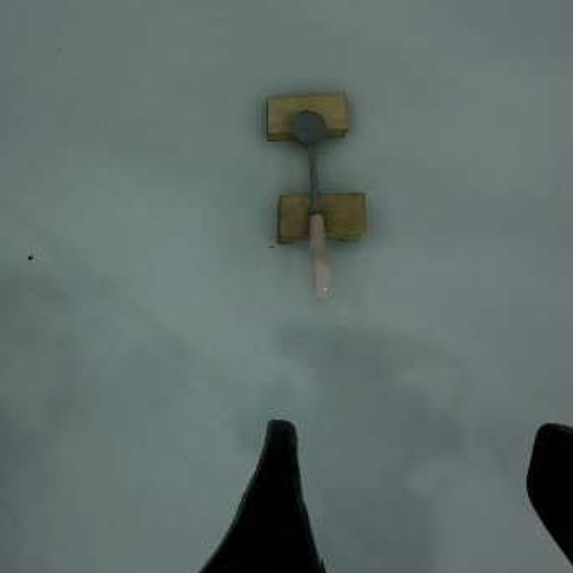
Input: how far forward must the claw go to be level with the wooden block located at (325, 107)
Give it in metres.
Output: 0.264 m
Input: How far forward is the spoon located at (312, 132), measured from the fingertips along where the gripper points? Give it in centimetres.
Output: 25.3 cm
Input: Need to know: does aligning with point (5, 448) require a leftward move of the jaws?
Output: yes
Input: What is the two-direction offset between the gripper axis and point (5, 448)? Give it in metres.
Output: left 0.220 m / down 0.132 m
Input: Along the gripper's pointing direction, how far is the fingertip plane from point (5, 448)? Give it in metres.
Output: 0.182 m
